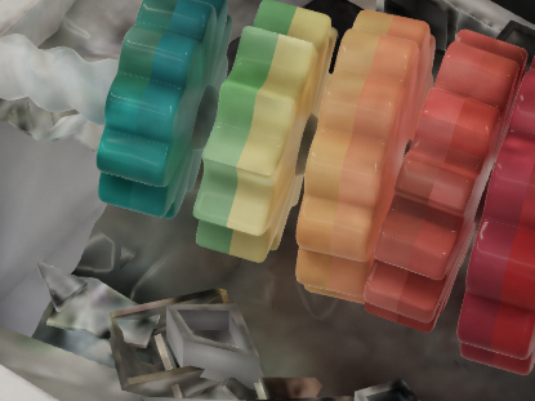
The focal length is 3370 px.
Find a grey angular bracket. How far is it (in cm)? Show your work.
Location: (232, 352)
Edge pixels: (212, 304), (212, 380)
Span in pixels = 380 - 304 = 76 px
True span ≈ 3.2 cm
Depth = focal length * true span / span in pixels = 3370 * 3.2 / 76 = 141.9 cm
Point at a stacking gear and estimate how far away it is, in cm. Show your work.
Location: (279, 48)
Edge pixels: (230, 255), (294, 6)
Span in pixels = sqrt((294 - 230)^2 + (255 - 6)^2) = 257 px
True span ≈ 10.9 cm
Depth = focal length * true span / span in pixels = 3370 * 10.9 / 257 = 142.9 cm
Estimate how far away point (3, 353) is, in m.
1.44
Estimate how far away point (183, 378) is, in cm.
140.7
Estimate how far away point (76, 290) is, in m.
1.42
